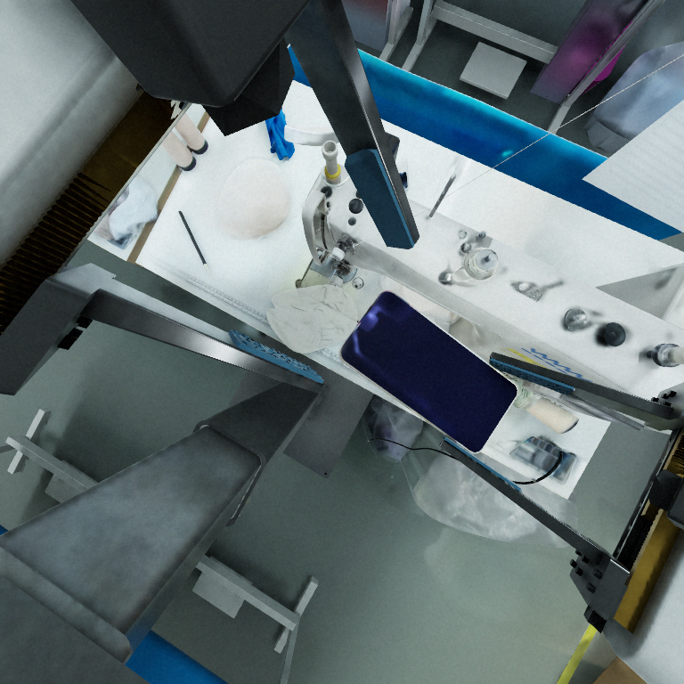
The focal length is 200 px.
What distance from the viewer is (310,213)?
7.84 inches

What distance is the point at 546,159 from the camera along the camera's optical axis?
1.483ft

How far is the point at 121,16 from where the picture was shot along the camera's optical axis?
0.076ft

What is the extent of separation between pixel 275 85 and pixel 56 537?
1.038ft

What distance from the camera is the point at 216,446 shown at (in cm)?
32.0

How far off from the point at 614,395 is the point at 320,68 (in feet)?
0.770

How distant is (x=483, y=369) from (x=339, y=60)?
20.9 cm

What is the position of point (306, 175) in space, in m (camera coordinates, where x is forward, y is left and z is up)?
(0.457, 0.080, 0.379)

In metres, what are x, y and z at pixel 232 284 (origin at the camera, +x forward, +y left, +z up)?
(0.463, 0.251, 0.132)

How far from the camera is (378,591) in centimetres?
116.8

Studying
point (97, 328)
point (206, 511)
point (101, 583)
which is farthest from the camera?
point (97, 328)

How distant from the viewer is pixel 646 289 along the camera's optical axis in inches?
9.52

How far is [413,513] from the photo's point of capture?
116.5 cm

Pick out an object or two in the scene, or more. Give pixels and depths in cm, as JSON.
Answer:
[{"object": "pink thread spool", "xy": [172, 147], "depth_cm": 42.3}, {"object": "beige cylinder", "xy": [547, 411], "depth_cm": 32.4}, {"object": "white cloth", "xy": [145, 202], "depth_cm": 46.7}, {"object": "black phone", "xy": [454, 392], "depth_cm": 17.9}]

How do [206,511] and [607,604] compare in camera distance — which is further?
[206,511]

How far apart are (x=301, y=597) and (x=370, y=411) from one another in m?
1.211

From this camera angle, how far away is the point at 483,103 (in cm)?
43.1

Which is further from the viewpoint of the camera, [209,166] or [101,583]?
[209,166]
